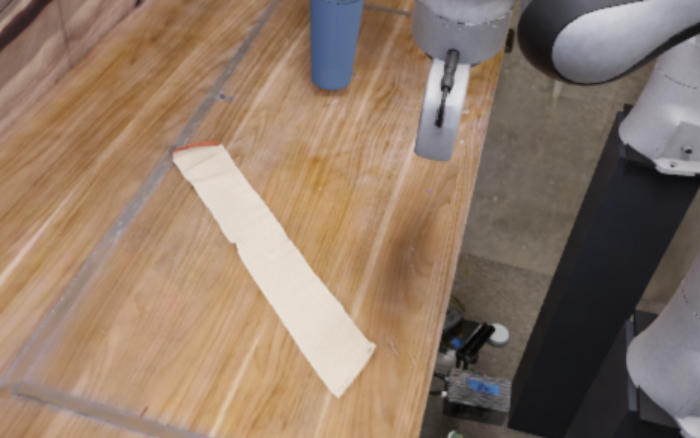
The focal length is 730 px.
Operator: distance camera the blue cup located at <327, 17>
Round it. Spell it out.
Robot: One hundred sixteen centimetres.
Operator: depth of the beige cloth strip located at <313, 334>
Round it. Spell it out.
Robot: Ninety-one centimetres.
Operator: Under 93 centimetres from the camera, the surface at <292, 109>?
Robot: No.
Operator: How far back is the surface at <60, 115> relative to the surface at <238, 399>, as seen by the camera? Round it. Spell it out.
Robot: Thirty-six centimetres.
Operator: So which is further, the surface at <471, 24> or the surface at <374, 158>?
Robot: The surface at <374, 158>.
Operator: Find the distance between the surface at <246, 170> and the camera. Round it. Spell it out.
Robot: One hundred twelve centimetres.
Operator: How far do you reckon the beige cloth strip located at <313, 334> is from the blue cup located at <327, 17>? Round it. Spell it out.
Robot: Fifty-three centimetres.
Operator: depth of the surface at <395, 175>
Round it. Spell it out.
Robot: One hundred fourteen centimetres.
